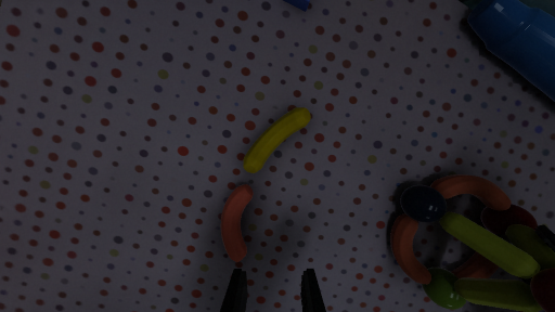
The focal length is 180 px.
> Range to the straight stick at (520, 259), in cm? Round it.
Approximately 12 centimetres.
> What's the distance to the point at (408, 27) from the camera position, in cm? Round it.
Approximately 18 centimetres.
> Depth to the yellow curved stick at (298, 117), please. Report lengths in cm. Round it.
Approximately 15 centimetres.
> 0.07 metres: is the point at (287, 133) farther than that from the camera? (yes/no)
Yes.
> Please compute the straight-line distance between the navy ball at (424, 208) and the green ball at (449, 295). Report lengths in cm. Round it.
Approximately 9 centimetres.
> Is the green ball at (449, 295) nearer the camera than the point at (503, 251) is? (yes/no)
No.
